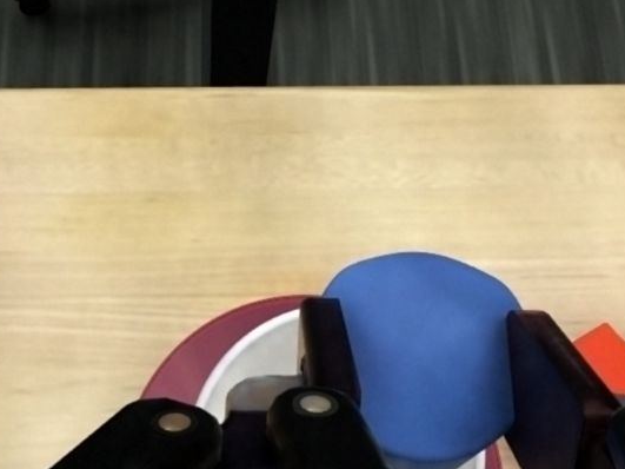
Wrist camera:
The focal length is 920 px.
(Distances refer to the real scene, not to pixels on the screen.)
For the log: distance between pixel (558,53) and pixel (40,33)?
I get 912 millimetres.
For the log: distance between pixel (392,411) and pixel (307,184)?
I get 253 millimetres.
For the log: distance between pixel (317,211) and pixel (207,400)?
I get 167 millimetres.
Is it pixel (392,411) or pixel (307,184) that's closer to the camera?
The nearer one is pixel (392,411).
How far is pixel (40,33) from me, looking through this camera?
About 1584 millimetres from the camera.
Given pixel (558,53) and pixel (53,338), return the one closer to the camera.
Pixel (53,338) is in front.
